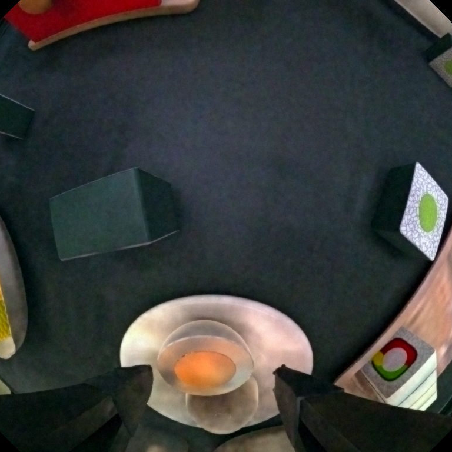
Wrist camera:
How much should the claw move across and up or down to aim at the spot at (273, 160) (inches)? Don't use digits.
Right one inch, up three inches
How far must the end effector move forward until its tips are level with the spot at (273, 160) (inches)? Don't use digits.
One inch
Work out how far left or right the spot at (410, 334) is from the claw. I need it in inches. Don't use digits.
Right four inches
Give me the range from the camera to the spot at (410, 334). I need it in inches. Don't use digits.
Three inches
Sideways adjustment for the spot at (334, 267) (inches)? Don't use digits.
Right two inches
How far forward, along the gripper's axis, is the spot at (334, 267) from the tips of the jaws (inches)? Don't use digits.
One inch
